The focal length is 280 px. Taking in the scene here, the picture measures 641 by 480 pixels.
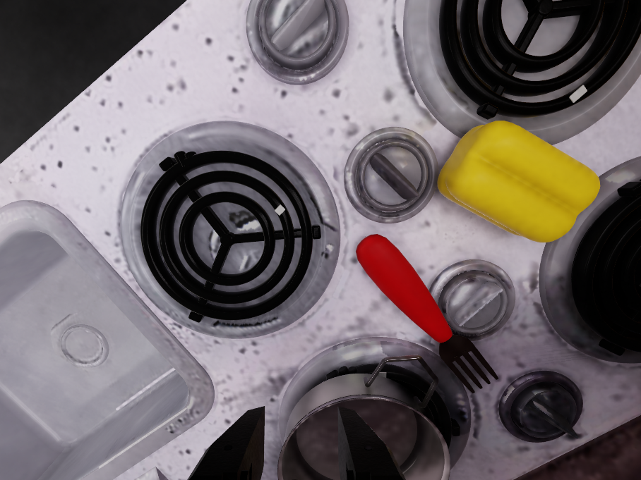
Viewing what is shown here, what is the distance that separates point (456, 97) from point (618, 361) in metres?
0.20

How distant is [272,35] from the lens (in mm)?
152

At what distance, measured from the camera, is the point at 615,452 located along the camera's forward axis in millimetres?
196

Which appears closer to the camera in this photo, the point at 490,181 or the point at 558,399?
the point at 490,181

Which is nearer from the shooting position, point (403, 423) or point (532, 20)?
point (532, 20)

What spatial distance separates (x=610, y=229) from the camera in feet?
0.55

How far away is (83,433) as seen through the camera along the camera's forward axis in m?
0.27

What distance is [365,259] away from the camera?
0.17 m

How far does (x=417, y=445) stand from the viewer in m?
0.19

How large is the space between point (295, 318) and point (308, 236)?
0.06 metres

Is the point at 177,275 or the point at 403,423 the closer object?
the point at 177,275

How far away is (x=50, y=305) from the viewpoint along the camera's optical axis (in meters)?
0.25

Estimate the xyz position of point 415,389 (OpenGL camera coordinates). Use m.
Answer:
(0.065, -0.104, -0.194)

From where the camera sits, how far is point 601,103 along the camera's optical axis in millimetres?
163

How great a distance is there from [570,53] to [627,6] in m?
0.03

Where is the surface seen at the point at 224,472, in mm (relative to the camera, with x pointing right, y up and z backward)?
(-27, -66, -75)

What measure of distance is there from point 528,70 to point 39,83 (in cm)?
89.8

